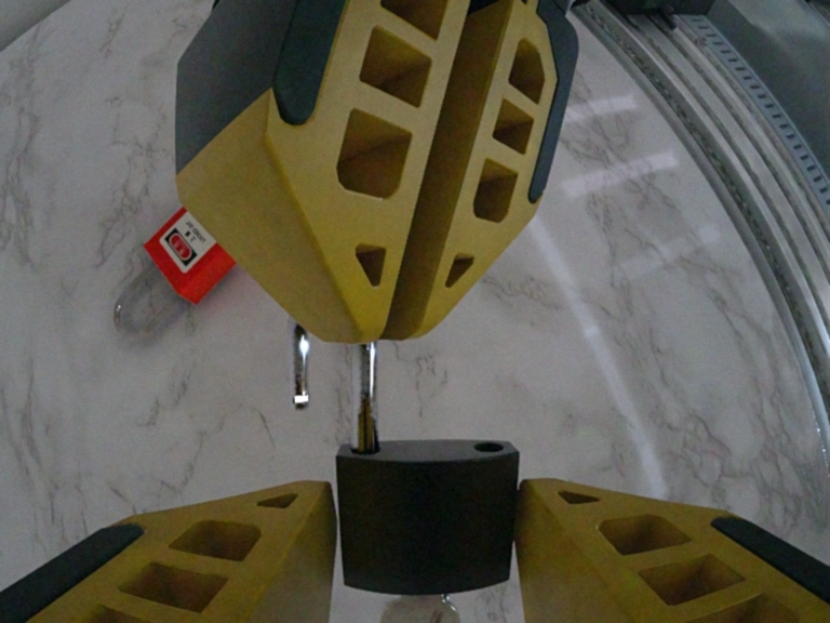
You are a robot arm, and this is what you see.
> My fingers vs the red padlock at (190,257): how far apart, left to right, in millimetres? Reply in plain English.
109 millimeters to the left, more or less.
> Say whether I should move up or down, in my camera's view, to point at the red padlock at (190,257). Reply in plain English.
Up, in the image.
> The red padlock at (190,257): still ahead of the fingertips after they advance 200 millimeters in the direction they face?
No.
